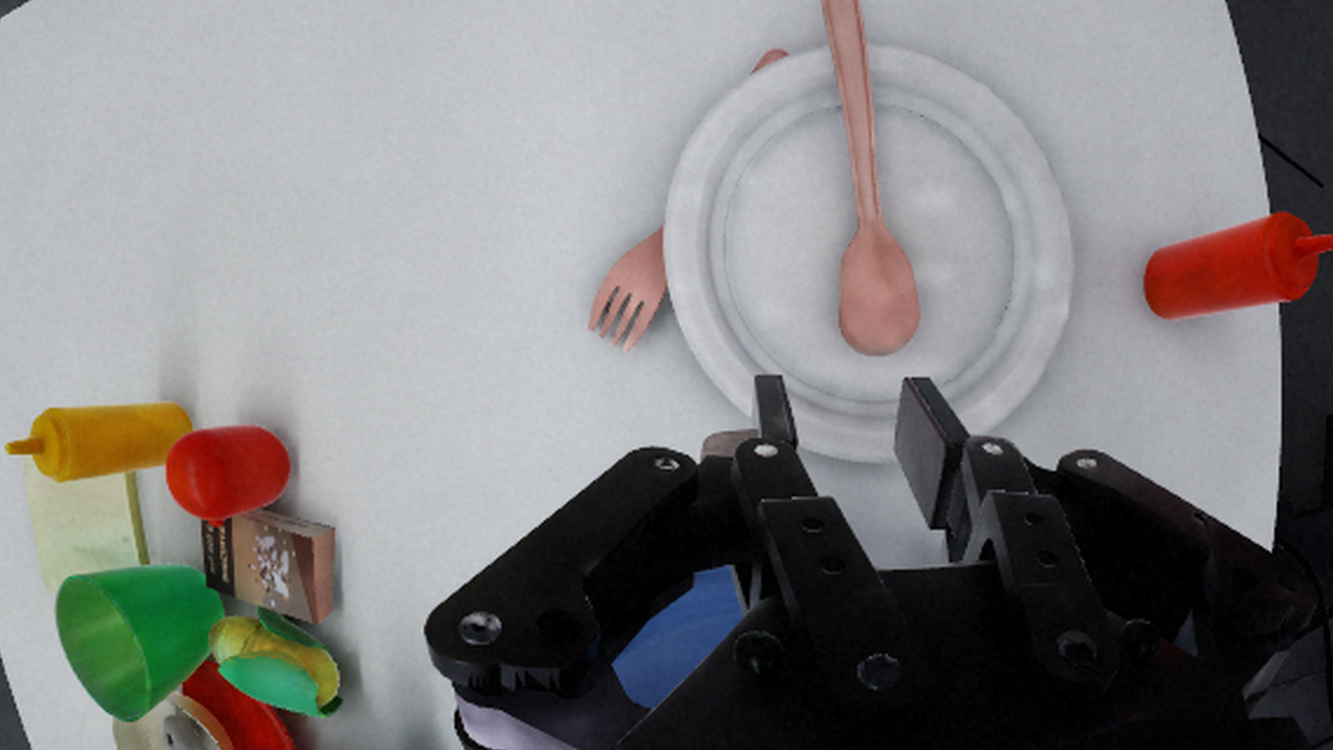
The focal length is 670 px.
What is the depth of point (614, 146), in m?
0.287
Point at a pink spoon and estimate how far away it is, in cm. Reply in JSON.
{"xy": [884, 331], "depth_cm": 26.9}
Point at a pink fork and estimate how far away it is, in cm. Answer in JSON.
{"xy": [633, 270], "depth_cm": 27.1}
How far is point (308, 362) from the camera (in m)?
0.286
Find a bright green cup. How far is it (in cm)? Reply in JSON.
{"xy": [155, 633], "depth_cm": 21.6}
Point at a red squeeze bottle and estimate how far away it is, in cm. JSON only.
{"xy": [1238, 256], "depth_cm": 20.7}
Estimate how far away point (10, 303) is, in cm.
29.3
